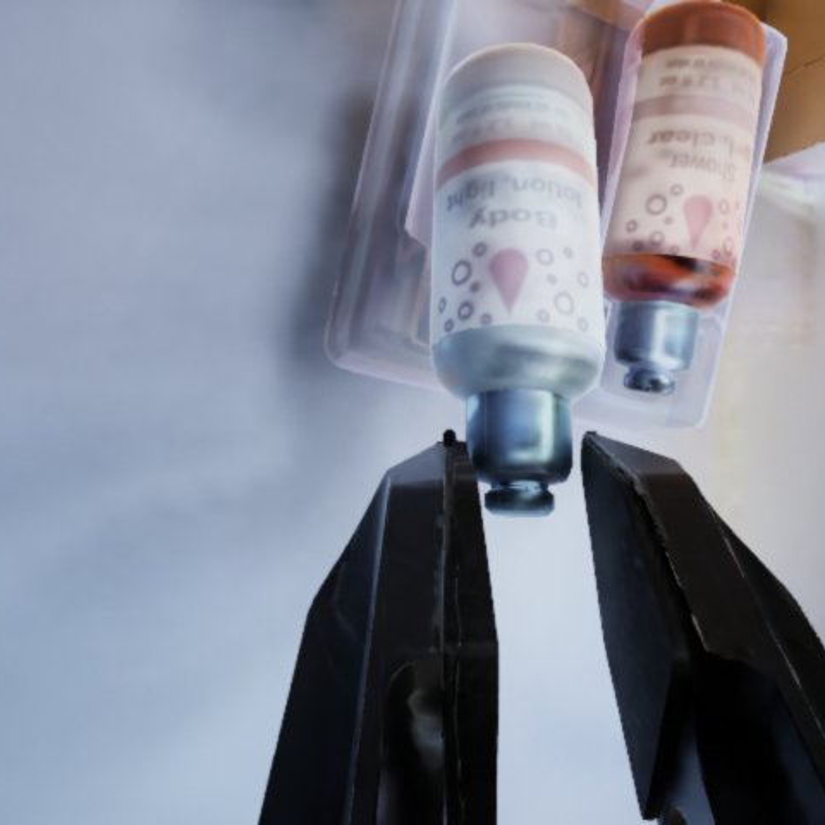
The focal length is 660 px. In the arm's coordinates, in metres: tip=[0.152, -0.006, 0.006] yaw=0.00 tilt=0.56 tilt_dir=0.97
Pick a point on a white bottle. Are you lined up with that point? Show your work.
White bottle: pixel (487, 234)
Where the gripper would land: (509, 445)
Gap right in the picture: about -0.006 m
Gap up in the picture: about 0.034 m
Picture right, in the arm's axes = (cos(yaw), sin(yaw)) = (cos(0.00), sin(0.00)) = (1.000, 0.000)
Picture up, in the arm's axes = (-sin(yaw), cos(yaw)) = (0.000, 1.000)
Move = gap right * picture right + gap up * picture up = -0.006 * (1.000, 0.000) + 0.034 * (0.000, 1.000) = (-0.006, 0.034) m
Goal = tip + move = (0.152, -0.006) + (-0.006, 0.034) = (0.146, 0.028) m
Length of the move = sqrt((-0.006)^2 + 0.034^2) = 0.035 m
Lined up (within 0.02 m)? 0.035 >= 0.02, so no
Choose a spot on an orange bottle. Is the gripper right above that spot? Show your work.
Orange bottle: pixel (698, 164)
Where the gripper would land: (509, 445)
Gap right in the picture: about 0.043 m
Gap up in the picture: about 0.052 m
Picture right, in the arm's axes = (cos(yaw), sin(yaw)) = (cos(0.00), sin(0.00)) = (1.000, 0.000)
Picture up, in the arm's axes = (-sin(yaw), cos(yaw)) = (0.000, 1.000)
Move = gap right * picture right + gap up * picture up = 0.043 * (1.000, 0.000) + 0.052 * (0.000, 1.000) = (0.043, 0.052) m
Goal = tip + move = (0.152, -0.006) + (0.043, 0.052) = (0.195, 0.046) m
Length of the move = sqrt(0.043^2 + 0.052^2) = 0.067 m
Lined up (within 0.02 m)? 0.067 >= 0.02, so no
